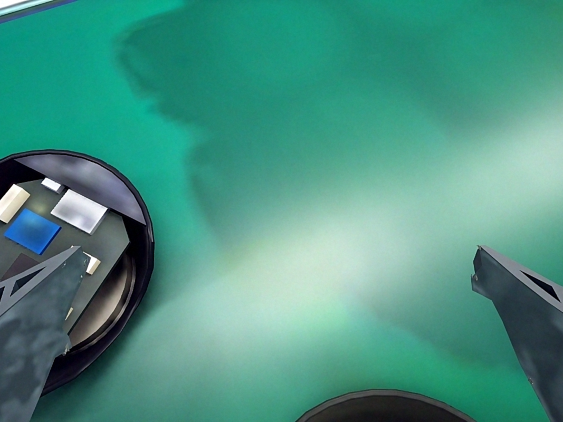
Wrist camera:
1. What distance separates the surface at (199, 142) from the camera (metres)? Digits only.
0.180
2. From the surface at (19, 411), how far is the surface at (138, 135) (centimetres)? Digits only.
13.9
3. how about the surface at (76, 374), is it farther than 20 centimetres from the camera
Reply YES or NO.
NO
